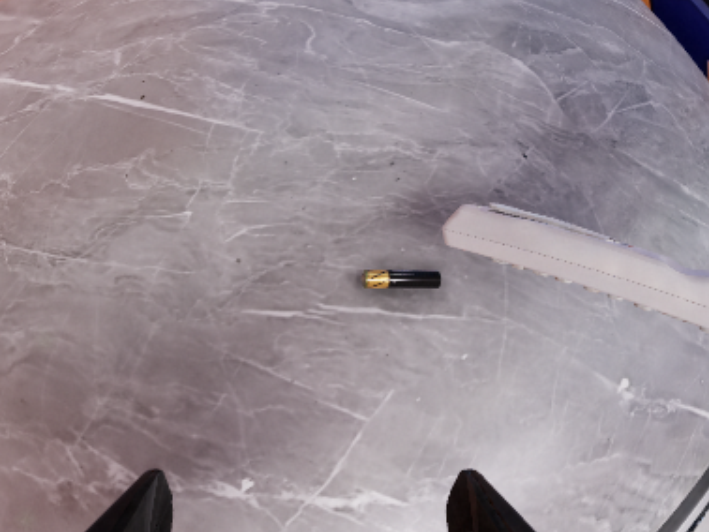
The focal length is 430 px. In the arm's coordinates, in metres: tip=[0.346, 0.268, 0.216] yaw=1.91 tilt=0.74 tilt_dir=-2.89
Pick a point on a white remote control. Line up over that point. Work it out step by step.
White remote control: at (621, 280)
Spot straight below the gripper: (292, 447)
Gap right in the image ≈ 0.113 m
Gap up in the image ≈ 0.060 m
Image right, in the arm's axes = (cos(yaw), sin(yaw)) = (cos(1.91), sin(1.91)) = (-0.333, 0.943)
Image up, in the arm's axes = (-sin(yaw), cos(yaw)) = (-0.943, -0.333)
Move = gap right * image right + gap up * image up = 0.113 * (-0.333, 0.943) + 0.060 * (-0.943, -0.333) = (-0.094, 0.087) m
Target = tip + move = (0.346, 0.268) + (-0.094, 0.087) = (0.252, 0.355) m
Distance to move = sqrt((-0.094)^2 + 0.087^2) = 0.128 m
Already lined up (within 0.02 m)? 0.128 >= 0.02, so no
